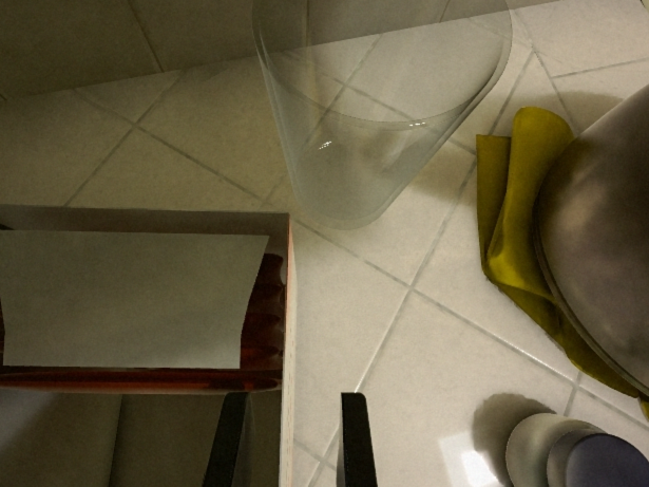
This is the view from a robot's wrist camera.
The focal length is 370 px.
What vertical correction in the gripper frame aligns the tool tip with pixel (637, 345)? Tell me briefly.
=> It's 1.3 inches down.
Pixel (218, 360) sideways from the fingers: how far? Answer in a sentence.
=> Centering the tool tip on pixel (218, 360) calls for a sideways translation of 0.9 inches left.
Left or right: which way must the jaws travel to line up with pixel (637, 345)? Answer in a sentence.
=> With respect to the fingers, pixel (637, 345) is located on the right.
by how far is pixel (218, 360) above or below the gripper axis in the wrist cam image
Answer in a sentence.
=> Seen from the wrist camera, pixel (218, 360) sits off the gripper axis vertically, at 0.5 inches up.
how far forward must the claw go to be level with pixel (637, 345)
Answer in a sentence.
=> Only counting the approach direction, pixel (637, 345) is forward of the fingertip plane by 2.4 inches.
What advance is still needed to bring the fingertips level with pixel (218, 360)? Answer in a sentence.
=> Pixel (218, 360) lies ahead of the gripper tips, along the gripper axis, by 0.3 inches.
